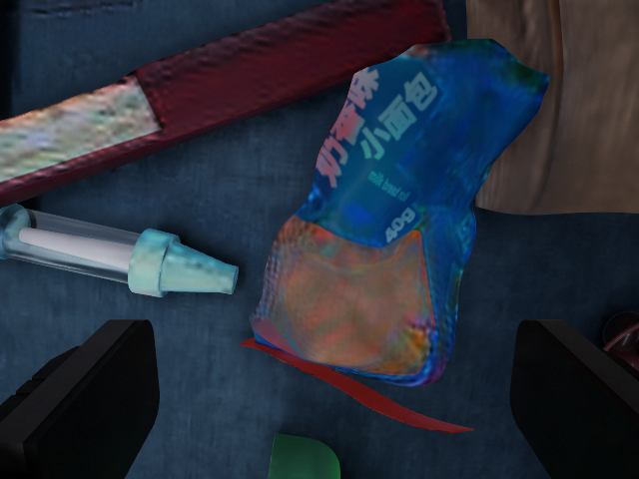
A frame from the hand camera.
The blue pouch at (388, 306) lies at roughly 7 in from the camera.
The vector from pixel (493, 390) to the blue pouch at (388, 306) has a length of 4 in.
Depth-wise, pixel (505, 62) exceeds pixel (609, 368) by 4 in.
The estimated distance from pixel (347, 389) to pixel (549, 87) is 5 in.
Of pixel (486, 159) and pixel (493, 390), the shallower in depth is pixel (486, 159).
The estimated depth of pixel (549, 87) from the camera is 7 in.
The range from the camera to pixel (347, 389) is 7 in.
